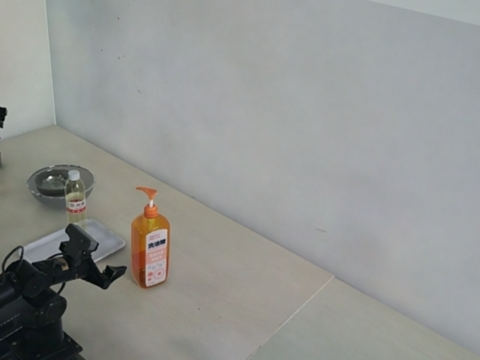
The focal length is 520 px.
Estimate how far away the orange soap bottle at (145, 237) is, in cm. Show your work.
Actual size ≈ 9.9 cm
Edge pixels: (131, 237), (169, 237)
Apparent size = 169 − 131 = 38 px
Depth = focal length × actual size / apparent size = 520 × 9.9 / 38 = 135.5 cm
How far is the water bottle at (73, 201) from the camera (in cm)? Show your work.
Actual size ≈ 5.4 cm
Edge pixels: (66, 202), (85, 200)
Apparent size = √((85 − 66)² + (202 − 200)²) = 19 px
Depth = focal length × actual size / apparent size = 520 × 5.4 / 19 = 147.8 cm
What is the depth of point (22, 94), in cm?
207.2
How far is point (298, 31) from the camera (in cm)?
134.8
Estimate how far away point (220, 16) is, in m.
1.490
